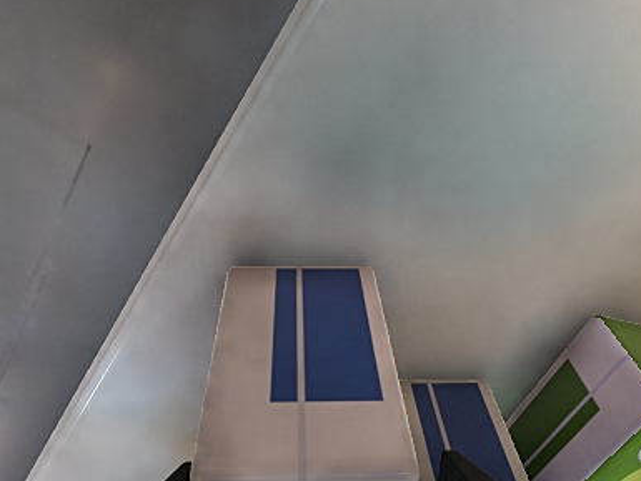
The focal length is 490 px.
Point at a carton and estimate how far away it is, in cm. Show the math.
Location: (288, 428)
Opposite edges: (190, 476), (419, 476)
Size in the image = 419 - 190 = 229 px
Actual size ≈ 3.8 cm
Distance = focal length × actual size / size in the image = 490 × 3.8 / 229 = 8.1 cm
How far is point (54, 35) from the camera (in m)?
0.790
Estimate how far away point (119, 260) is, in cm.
104.6
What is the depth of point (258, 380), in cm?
9.7
